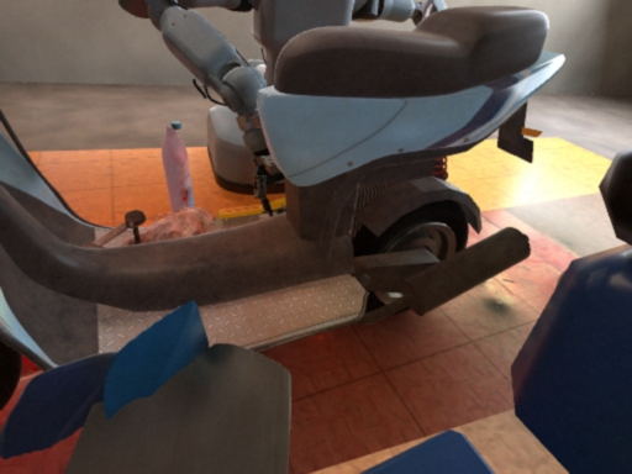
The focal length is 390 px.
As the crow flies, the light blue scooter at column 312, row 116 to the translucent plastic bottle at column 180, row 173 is 0.838 m.
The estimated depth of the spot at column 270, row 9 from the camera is 1.142 m.
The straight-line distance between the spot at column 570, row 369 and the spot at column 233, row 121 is 1.462 m.
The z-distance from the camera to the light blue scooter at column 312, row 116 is 0.610 m.
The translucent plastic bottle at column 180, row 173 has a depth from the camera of 1.312 m.
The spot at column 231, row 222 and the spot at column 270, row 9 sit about 0.675 m from each other.
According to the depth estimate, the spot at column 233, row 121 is 1.570 m from the camera.
